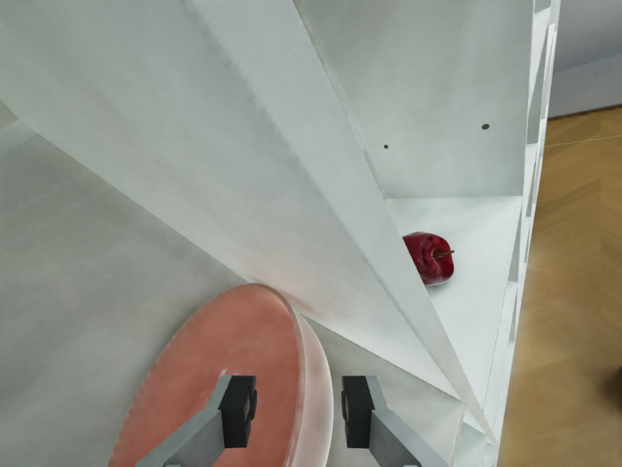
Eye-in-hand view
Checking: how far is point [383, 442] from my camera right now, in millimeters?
75
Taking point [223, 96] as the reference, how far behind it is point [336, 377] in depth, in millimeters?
142
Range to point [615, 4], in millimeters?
817
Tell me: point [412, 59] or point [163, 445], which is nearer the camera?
point [163, 445]
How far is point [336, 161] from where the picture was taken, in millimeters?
30
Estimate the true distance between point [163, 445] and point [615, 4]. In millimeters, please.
1668
